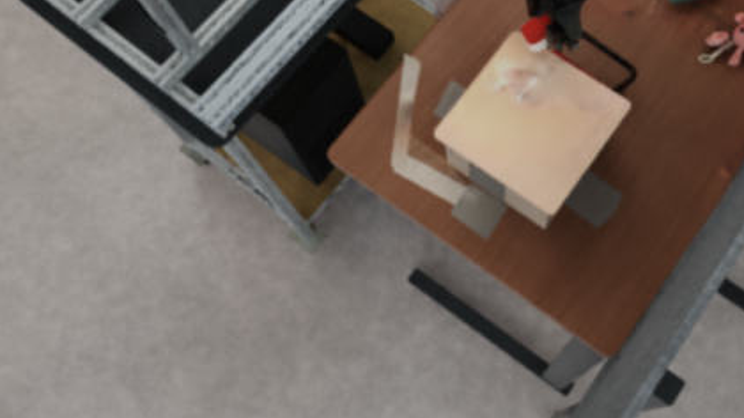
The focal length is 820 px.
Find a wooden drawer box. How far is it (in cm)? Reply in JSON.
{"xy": [537, 119], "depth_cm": 87.0}
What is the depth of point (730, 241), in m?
0.611
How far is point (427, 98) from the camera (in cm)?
98.9
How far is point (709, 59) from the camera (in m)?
1.011
